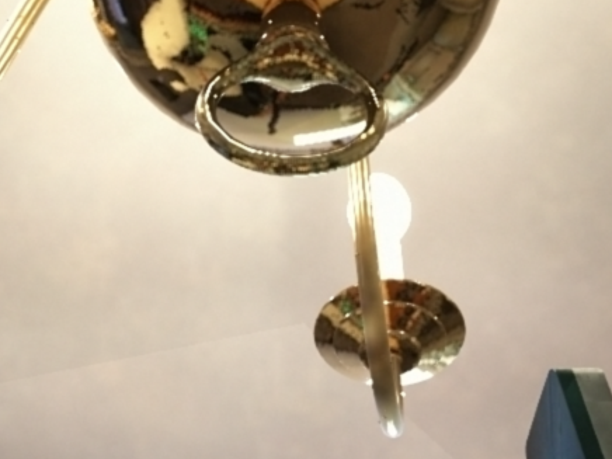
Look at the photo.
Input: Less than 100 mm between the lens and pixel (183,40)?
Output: no
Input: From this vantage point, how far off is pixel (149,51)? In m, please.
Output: It's about 0.214 m away.
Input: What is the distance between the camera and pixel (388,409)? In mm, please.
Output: Estimated at 355 mm.
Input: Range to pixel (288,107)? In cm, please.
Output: Its depth is about 22.2 cm.
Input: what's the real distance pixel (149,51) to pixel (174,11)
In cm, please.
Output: They're about 1.5 cm apart.
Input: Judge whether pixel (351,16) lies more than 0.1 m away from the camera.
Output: yes
